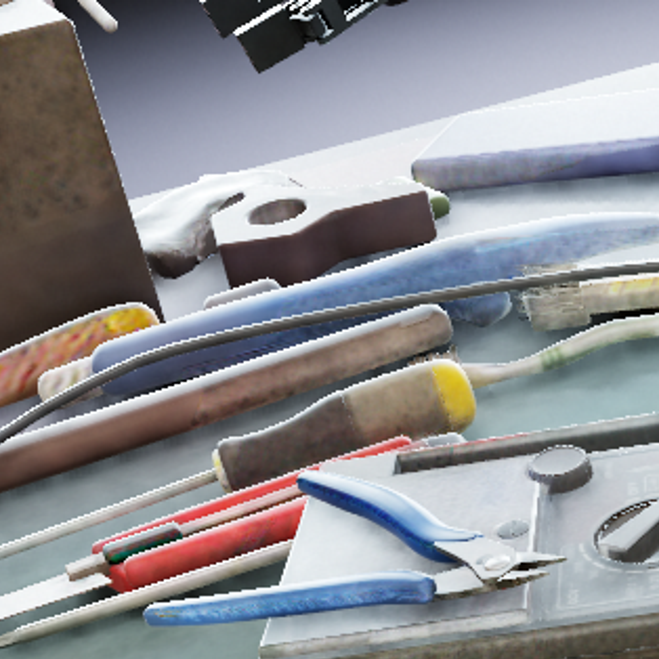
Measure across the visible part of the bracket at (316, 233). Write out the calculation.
Real size ≈ 10.5 cm
Endpoints: (216, 238), (436, 229)
Size in the image = √((436 − 216)² + (238 − 229)²) = 220 px
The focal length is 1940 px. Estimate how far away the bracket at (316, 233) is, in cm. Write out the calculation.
Depth = focal length × real size ÷ size in the image = 1940 × 10.5 ÷ 220 = 92.6 cm
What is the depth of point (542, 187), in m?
0.994
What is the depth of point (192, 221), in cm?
98.4
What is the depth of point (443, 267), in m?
0.847
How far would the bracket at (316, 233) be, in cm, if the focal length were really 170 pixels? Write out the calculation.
Depth = focal length × real size ÷ size in the image = 170 × 10.5 ÷ 220 = 8.1 cm
